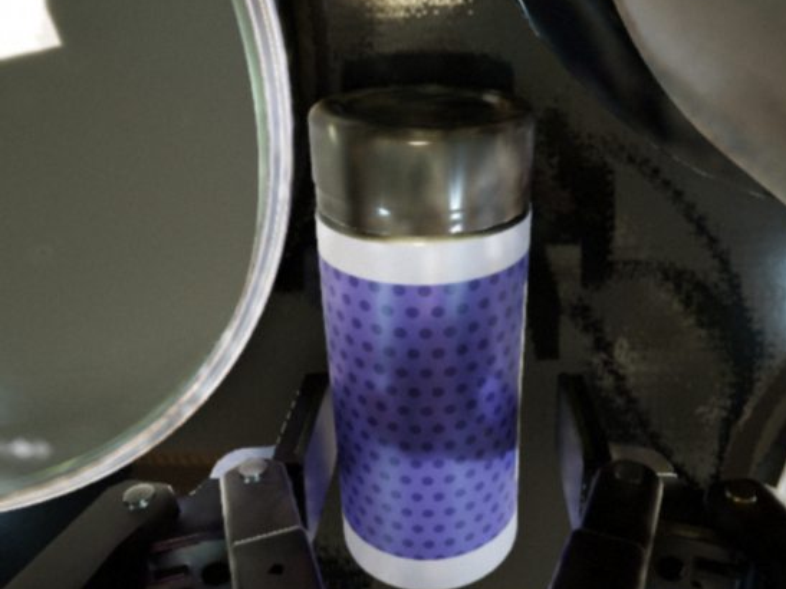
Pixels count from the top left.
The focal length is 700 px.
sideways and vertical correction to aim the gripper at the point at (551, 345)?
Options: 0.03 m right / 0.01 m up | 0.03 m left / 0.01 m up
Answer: 0.03 m right / 0.01 m up
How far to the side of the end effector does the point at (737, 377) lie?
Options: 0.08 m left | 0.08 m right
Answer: 0.08 m right
